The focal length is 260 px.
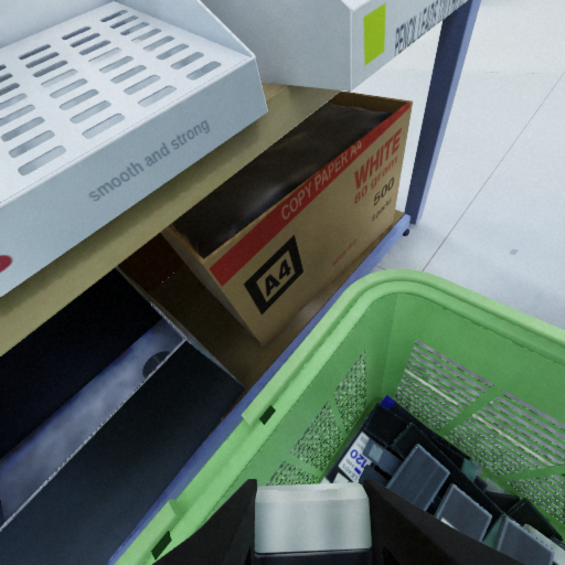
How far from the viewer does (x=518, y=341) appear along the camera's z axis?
0.16 metres

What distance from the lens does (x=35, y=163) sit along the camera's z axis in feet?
0.41

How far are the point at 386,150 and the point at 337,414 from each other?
12.39 inches

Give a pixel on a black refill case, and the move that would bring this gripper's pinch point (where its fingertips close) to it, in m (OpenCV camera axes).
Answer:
(411, 439), offset (0.122, 0.095, 0.187)

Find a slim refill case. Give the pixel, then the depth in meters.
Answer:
[386,464], 0.264 meters

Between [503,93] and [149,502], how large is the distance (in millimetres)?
1121

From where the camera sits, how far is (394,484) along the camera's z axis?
0.24 m

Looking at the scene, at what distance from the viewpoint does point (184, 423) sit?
275 mm

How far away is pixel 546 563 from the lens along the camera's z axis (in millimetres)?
197

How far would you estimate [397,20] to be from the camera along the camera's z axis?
5.20 inches

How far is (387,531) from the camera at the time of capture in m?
0.06

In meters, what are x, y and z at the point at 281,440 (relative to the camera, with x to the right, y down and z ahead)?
(0.000, 0.108, 0.177)

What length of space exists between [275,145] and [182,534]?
0.38 metres

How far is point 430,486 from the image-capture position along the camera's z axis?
23.5cm

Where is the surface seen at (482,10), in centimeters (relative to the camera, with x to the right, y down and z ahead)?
(82.1, -111.5, 106.7)

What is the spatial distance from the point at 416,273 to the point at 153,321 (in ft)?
1.32

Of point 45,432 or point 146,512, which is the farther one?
point 45,432

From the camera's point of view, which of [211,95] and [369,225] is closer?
[211,95]

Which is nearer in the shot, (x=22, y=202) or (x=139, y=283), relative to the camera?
(x=22, y=202)

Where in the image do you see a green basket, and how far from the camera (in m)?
(379,320), 0.218 m
